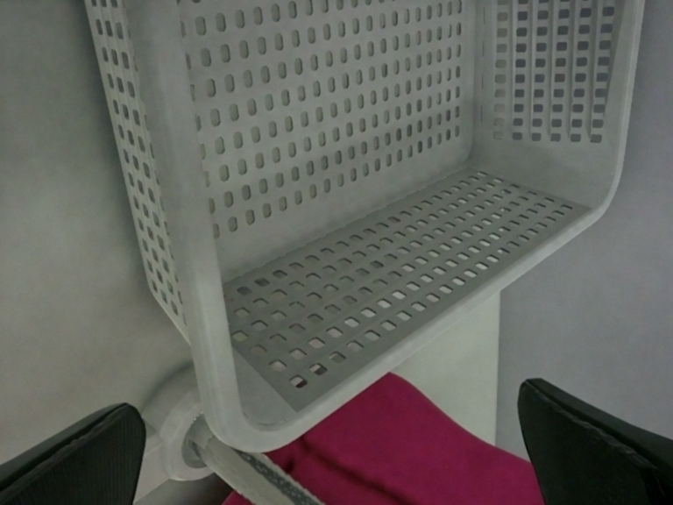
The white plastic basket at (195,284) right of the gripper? Nope.
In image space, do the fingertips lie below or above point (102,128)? Below.
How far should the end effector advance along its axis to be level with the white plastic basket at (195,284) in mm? 64
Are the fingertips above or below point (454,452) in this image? Above.
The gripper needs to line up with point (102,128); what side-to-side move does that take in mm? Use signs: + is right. -94
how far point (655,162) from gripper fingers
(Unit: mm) 406
